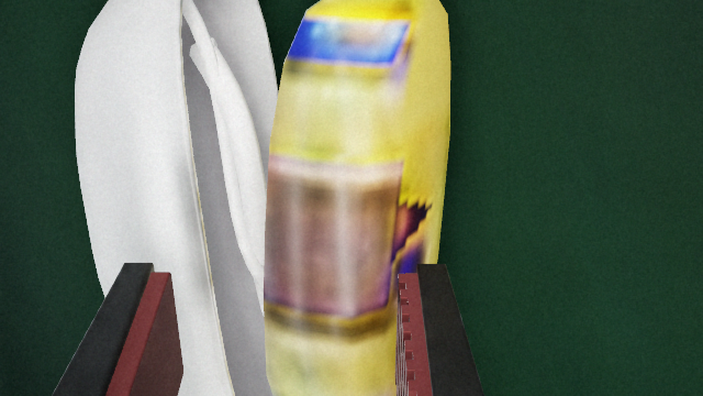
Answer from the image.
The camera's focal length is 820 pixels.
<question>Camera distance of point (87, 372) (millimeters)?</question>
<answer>108 millimeters</answer>
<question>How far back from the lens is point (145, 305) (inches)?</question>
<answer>4.8 inches</answer>
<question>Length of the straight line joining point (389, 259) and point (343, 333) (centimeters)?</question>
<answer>1.4 centimeters</answer>
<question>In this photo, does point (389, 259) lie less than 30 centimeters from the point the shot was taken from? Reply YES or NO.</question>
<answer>YES</answer>
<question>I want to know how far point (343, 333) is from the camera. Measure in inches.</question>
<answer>5.2 inches</answer>
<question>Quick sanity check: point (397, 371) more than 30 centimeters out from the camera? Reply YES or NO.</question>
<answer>NO</answer>
